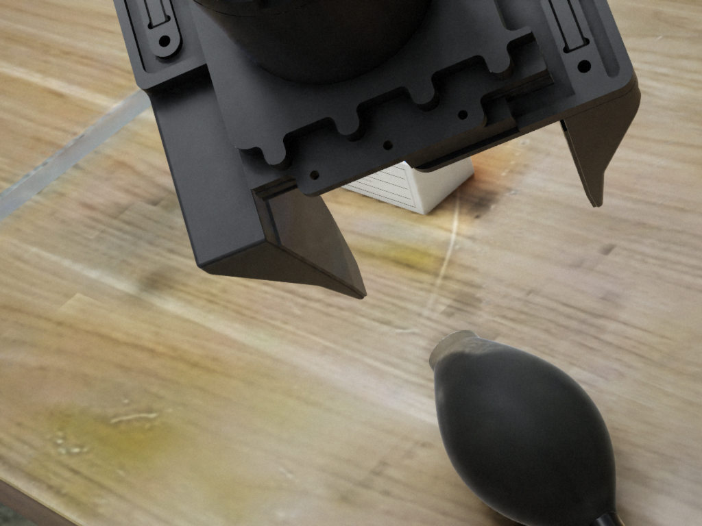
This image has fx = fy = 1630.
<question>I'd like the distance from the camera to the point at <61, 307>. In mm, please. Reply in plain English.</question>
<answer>The camera is separated from the point at <61, 307> by 754mm.</answer>
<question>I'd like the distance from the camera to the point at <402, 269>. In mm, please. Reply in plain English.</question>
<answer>The camera is separated from the point at <402, 269> by 709mm.</answer>
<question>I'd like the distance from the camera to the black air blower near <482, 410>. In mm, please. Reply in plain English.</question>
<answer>The camera is separated from the black air blower near <482, 410> by 554mm.</answer>
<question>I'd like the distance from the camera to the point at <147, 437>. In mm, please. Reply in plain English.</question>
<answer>The camera is separated from the point at <147, 437> by 667mm.</answer>
